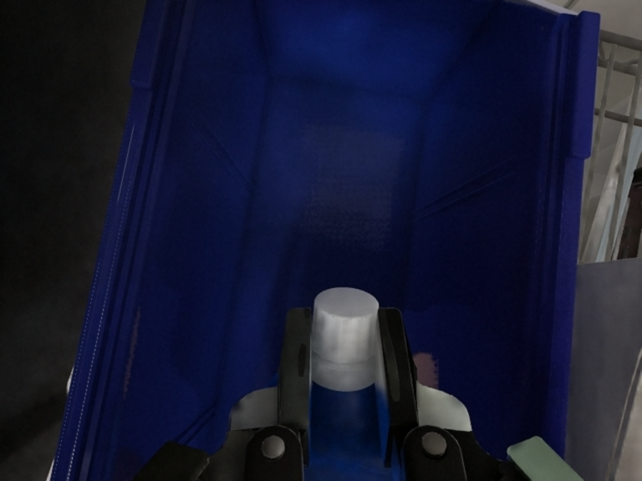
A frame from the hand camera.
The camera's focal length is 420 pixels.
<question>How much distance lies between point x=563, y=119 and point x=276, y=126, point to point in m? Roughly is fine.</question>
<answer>0.16 m</answer>
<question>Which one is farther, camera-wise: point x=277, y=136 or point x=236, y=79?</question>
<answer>The farther one is point x=277, y=136.</answer>
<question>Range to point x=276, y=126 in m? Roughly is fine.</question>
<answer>It's 0.25 m away.</answer>
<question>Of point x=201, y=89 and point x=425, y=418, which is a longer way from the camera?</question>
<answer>I think point x=201, y=89.</answer>
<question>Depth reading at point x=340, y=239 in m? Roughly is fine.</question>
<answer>About 0.24 m from the camera.</answer>
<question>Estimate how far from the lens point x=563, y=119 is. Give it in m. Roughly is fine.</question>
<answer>Roughly 0.13 m from the viewpoint.</answer>
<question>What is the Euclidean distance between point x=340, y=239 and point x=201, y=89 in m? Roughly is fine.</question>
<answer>The distance is about 0.12 m.</answer>
